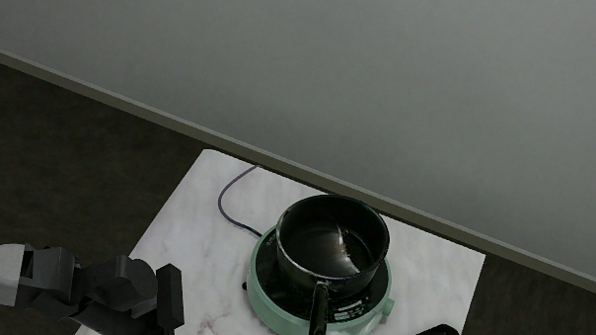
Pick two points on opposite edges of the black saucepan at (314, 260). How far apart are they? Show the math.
Physical size ≈ 18.6 cm
Edges: (275, 233), (360, 291)
Size in pixels = sqrt((360 - 275)^2 + (291 - 233)^2) = 103 px
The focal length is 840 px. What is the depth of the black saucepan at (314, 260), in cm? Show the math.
Depth = focal length * physical size / size in pixels = 840 * 18.6 / 103 = 151.7 cm
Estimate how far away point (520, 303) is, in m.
2.62
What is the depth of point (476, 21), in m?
2.19
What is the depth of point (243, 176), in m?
1.78
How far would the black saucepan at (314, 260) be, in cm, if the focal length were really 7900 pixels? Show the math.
Depth = focal length * physical size / size in pixels = 7900 * 18.6 / 103 = 1426.6 cm
